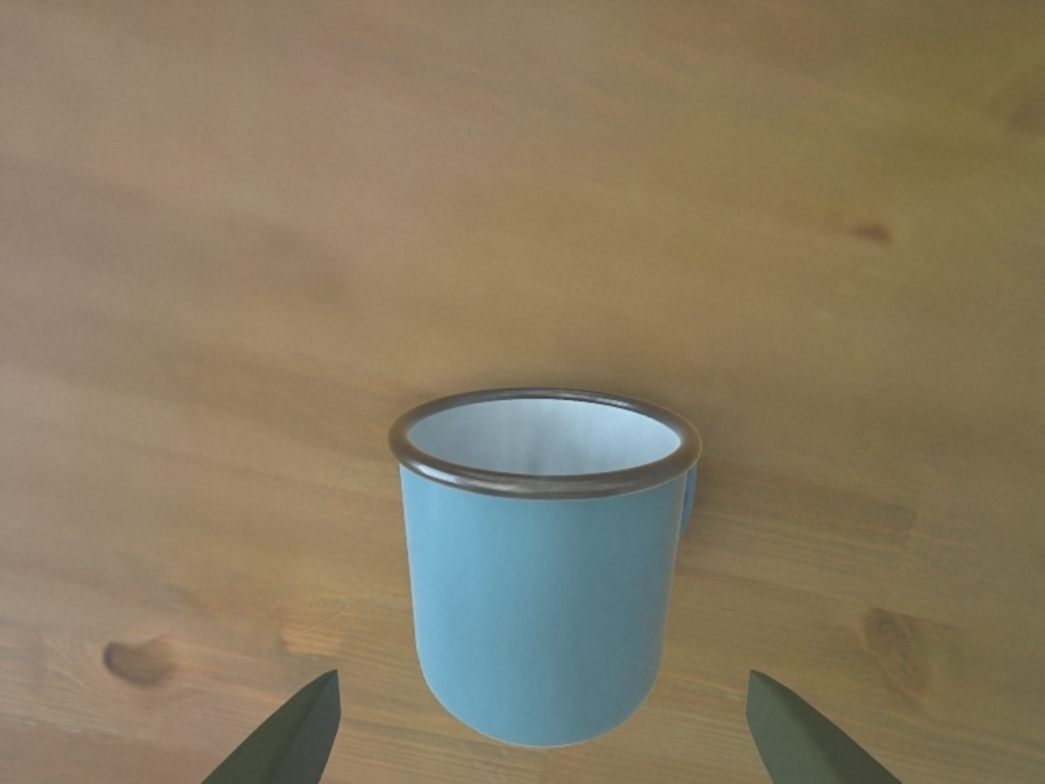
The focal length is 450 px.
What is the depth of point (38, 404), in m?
0.184
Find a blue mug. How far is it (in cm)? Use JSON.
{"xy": [581, 596], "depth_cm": 10.4}
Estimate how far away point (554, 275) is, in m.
0.175
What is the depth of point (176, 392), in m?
0.183
